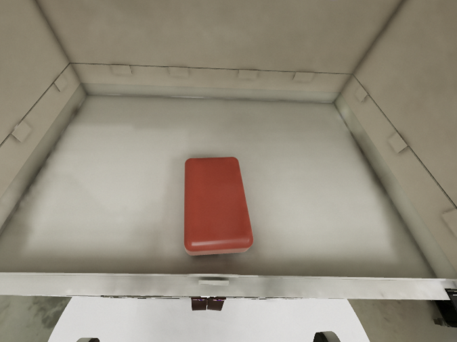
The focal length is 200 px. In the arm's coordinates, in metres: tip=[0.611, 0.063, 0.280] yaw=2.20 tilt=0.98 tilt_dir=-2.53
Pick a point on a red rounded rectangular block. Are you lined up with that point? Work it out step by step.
Red rounded rectangular block: pixel (211, 222)
Where the gripper would land if lowered vertically: (202, 302)
Error right in the picture ≈ 0.006 m
Error up in the picture ≈ 0.060 m
Picture right, in the arm's axes = (cos(yaw), sin(yaw)) = (cos(2.20), sin(2.20)) = (-0.589, 0.808)
Picture up, in the arm's axes = (-sin(yaw), cos(yaw)) = (-0.808, -0.589)
Move = error right · picture right + error up · picture up = 0.006 · (-0.589, 0.808) + 0.060 · (-0.808, -0.589) = (-0.052, -0.030) m
New position = tip + move = (0.611, 0.063) + (-0.052, -0.030) = (0.559, 0.033) m
Distance to move = √((-0.052)² + (-0.030)²) = 0.060 m
Lined up (within 0.02 m)? 0.060 ≥ 0.02, so no
